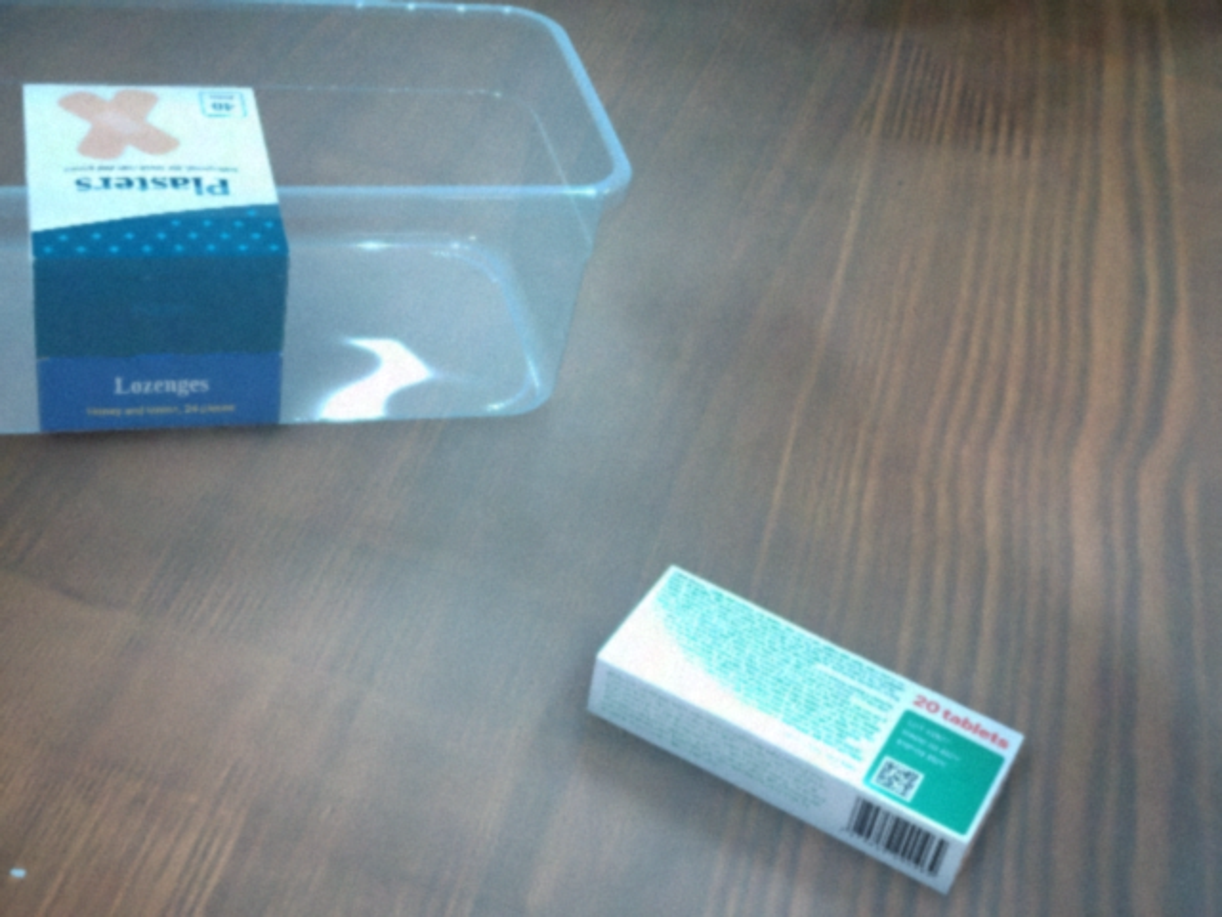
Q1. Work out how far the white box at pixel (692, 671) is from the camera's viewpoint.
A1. about 547 millimeters

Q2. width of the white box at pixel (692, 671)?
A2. about 52 millimeters

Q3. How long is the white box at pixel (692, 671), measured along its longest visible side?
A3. about 118 millimeters

